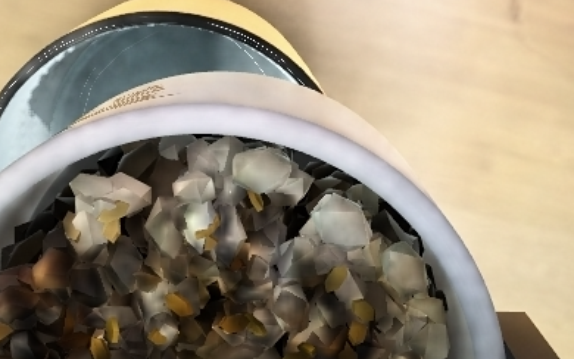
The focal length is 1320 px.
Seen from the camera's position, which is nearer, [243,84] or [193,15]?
[243,84]

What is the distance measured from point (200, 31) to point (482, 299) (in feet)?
0.553

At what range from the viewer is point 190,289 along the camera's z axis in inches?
7.04

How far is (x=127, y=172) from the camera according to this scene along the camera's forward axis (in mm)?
179

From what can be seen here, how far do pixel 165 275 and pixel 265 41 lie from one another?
7.3 cm

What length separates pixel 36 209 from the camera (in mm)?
213

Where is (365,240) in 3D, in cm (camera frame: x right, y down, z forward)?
(1.1, 0.8, 17.6)

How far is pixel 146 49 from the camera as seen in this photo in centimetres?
32.3

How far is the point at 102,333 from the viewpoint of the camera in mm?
181

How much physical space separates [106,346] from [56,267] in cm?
1.3

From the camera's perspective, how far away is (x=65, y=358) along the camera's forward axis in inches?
7.21

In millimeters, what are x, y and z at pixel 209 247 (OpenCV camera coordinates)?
(-10, 9, 175)

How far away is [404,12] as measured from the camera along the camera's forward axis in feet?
1.095

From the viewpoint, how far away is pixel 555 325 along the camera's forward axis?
1.152 ft

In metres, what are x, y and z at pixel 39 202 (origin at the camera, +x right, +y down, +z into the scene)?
(-0.040, 0.004, 0.212)

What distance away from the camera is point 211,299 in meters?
0.189

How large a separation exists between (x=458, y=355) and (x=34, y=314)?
0.059 metres

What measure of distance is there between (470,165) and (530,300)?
0.040m

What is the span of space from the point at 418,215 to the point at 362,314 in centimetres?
2.1
